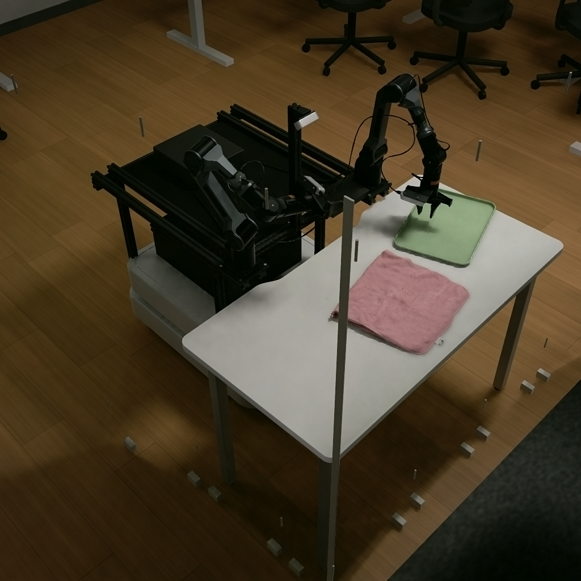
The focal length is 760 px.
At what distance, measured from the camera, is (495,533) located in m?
2.606

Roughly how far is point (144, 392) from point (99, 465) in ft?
1.195

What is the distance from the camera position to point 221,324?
2310 mm

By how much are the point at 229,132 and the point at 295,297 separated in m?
0.966

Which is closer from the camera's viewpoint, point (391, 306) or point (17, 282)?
point (391, 306)

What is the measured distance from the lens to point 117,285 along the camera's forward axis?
139.50 inches

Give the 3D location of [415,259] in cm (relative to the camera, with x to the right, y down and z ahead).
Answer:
(41.2, -10.2, 251.5)

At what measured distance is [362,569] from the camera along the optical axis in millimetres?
2524

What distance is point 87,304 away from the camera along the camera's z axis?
3.455m

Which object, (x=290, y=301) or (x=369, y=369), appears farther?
(x=290, y=301)

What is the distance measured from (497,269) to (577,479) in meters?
0.883

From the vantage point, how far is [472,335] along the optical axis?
2287 mm

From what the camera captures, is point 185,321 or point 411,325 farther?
point 185,321

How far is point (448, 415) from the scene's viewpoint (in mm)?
2979

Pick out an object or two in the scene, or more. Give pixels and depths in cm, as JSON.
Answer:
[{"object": "pink towel", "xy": [399, 308], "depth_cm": 233.3}]

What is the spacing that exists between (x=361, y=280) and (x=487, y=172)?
6.657 ft

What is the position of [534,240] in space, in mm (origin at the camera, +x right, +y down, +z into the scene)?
(827, -168, 2577)

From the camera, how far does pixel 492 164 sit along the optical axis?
4.220m
